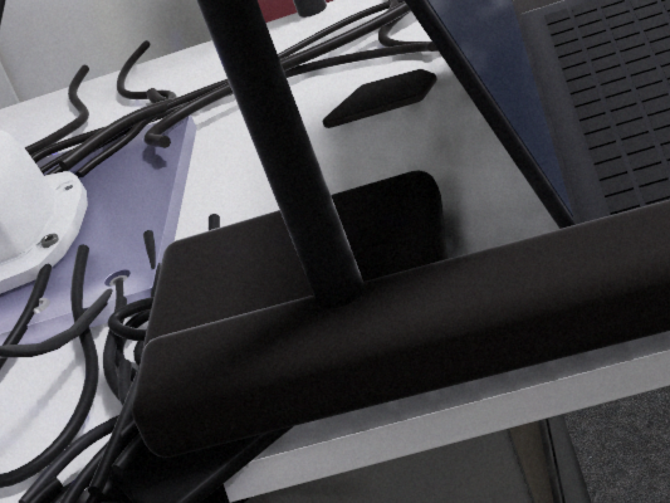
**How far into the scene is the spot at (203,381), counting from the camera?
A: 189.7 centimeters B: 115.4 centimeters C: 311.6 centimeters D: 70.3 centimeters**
D

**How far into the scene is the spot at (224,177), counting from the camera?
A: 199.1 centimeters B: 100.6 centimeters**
B

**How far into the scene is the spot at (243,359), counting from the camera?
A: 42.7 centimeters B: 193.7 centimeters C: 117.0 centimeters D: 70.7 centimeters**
D

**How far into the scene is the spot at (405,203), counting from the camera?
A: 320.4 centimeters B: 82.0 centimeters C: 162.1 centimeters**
B

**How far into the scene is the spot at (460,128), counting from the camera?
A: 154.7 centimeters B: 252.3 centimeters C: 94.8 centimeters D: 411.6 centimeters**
C

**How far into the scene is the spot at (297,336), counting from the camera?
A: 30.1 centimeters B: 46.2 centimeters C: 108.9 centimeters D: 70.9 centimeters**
D

